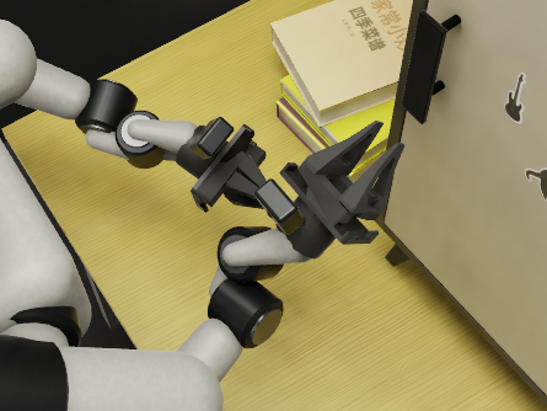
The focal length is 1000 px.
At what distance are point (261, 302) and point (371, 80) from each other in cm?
49.4

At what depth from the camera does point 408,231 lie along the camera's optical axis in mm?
1240

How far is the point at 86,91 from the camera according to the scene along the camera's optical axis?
118.1 cm

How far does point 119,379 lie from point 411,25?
1.455 feet

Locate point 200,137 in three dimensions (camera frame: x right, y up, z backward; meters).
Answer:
(-0.078, 0.073, -1.076)

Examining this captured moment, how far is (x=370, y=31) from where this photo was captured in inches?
57.40

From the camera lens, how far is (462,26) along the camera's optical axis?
89.4cm

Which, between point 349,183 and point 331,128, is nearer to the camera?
point 349,183

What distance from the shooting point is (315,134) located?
4.812 feet

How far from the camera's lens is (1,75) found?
89.6 centimetres

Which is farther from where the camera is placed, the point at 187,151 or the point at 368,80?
the point at 368,80

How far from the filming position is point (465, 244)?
1132 millimetres

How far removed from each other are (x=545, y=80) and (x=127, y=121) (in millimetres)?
513

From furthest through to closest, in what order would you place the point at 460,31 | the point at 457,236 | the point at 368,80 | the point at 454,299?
the point at 368,80, the point at 454,299, the point at 457,236, the point at 460,31

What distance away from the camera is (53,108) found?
1.174m

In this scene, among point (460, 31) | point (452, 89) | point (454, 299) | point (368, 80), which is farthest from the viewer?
point (368, 80)

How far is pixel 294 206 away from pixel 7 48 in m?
0.298

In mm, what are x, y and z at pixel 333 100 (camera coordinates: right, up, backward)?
(83, 146, -1400)

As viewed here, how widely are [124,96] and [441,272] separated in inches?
17.16

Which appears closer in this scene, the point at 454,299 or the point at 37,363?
the point at 37,363

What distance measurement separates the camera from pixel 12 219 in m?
0.764

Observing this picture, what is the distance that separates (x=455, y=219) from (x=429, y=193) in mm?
42

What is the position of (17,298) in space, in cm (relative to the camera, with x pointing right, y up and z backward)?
(-19.1, -7.0, -74.0)
